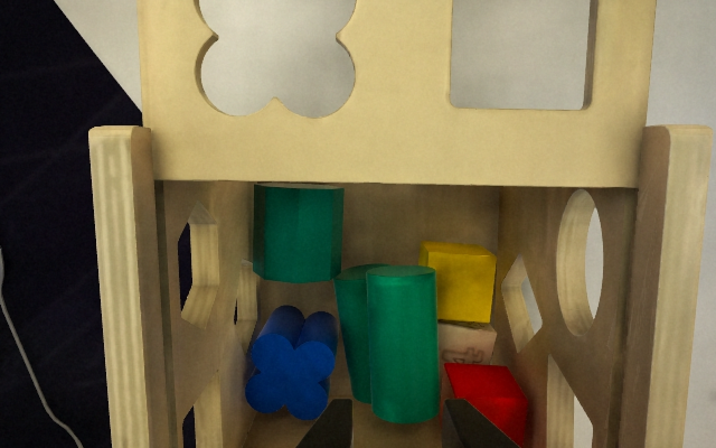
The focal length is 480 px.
### Sideways move to line up with the green cylinder near column 404, row 397, please.
0.011 m right.

### Based on this wrist cam shot, is the spot at column 337, row 72 left of where the TCP is now? Write 1 for yes and 0 for no.
1

### Would the hand remain short of the green prism block near column 302, row 253 following a 0.2 m forward move along its axis? Write 1 for yes and 0 for no.
0

### Is the yellow cube near column 464, row 297 beyond where the jaws end up after a 0.06 m advance along their pointing direction? Write 1 for yes and 0 for no.
1

### How far to the side of the end effector does the green prism block near column 302, row 253 lie?
0.031 m left.

